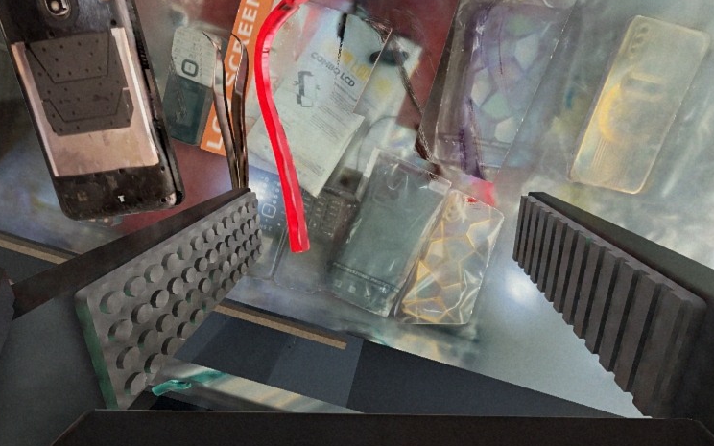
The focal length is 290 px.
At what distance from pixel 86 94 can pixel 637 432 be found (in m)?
0.241

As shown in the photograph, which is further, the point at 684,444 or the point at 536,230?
the point at 536,230

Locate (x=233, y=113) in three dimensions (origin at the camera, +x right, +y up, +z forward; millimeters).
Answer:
(-66, 64, 166)

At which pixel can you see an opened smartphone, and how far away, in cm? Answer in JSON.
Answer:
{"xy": [75, 15], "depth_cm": 15.9}

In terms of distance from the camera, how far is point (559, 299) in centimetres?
6.8

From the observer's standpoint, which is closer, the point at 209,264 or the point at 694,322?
the point at 694,322

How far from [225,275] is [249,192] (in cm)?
2.6

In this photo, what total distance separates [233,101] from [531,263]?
0.164 meters

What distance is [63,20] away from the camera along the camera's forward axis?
6.32 inches

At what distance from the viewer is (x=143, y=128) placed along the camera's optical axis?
6.79 inches

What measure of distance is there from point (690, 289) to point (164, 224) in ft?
0.308

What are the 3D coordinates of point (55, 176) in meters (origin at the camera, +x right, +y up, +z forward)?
(-0.170, 0.030, 0.188)

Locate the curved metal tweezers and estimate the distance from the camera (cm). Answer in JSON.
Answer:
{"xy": [239, 157], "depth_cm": 17.3}

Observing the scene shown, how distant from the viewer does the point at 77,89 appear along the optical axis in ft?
0.560

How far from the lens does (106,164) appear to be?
0.595 feet

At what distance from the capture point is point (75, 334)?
4.8 cm

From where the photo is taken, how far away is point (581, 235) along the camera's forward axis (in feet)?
0.192

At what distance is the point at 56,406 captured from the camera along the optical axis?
0.047 meters

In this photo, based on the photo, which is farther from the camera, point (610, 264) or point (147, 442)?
point (610, 264)
